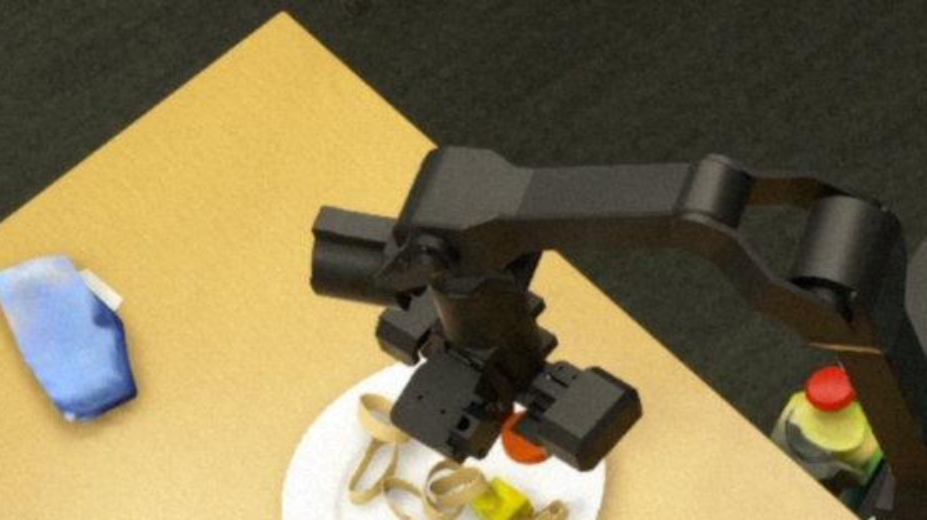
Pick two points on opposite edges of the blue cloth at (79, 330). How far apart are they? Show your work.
Real span ~ 7.6 cm
Edges: (21, 355), (118, 315)
Span in pixels = sqrt((118 - 21)**2 + (355 - 315)**2) = 105 px
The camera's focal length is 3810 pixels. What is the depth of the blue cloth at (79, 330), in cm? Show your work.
Depth = focal length * real span / span in pixels = 3810 * 7.6 / 105 = 275.8 cm
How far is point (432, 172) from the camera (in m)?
2.32
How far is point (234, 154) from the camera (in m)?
2.83
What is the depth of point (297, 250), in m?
2.76
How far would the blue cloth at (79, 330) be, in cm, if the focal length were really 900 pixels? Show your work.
Depth = focal length * real span / span in pixels = 900 * 7.6 / 105 = 65.1 cm
